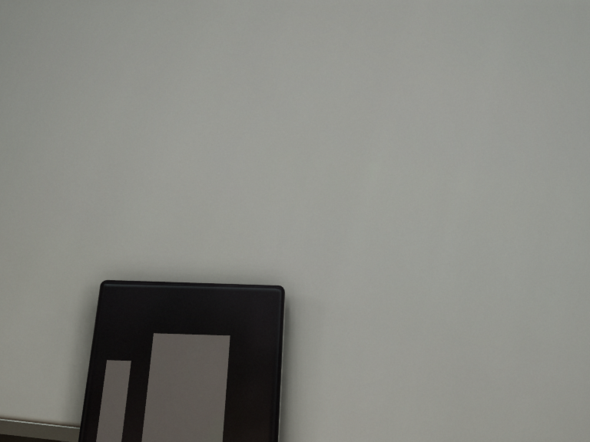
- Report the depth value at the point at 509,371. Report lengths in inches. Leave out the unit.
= 7.1
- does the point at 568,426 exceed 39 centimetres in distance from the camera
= No
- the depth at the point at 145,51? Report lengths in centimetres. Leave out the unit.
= 21.6
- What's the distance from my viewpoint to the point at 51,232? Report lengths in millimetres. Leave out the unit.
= 196
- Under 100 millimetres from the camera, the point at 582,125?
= No
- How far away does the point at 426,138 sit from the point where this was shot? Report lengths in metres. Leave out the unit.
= 0.205
